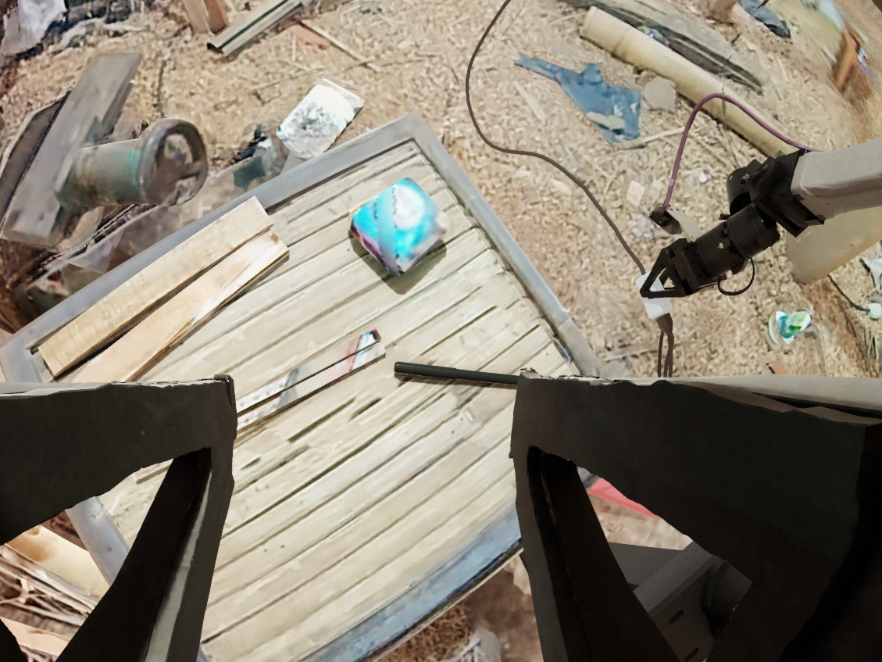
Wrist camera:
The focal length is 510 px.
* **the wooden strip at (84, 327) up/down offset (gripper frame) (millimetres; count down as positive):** 69
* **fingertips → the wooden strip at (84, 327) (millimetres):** 323
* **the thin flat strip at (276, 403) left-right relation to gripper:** left
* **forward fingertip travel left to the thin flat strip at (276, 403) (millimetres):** 233
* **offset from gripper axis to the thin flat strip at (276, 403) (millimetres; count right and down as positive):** -74, 121
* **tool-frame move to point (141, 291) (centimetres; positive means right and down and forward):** -17.5, 4.8, 25.4
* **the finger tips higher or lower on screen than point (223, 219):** lower
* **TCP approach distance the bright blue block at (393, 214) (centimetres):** 30.3
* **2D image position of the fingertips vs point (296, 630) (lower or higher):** higher
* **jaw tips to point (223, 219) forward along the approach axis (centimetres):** 29.3
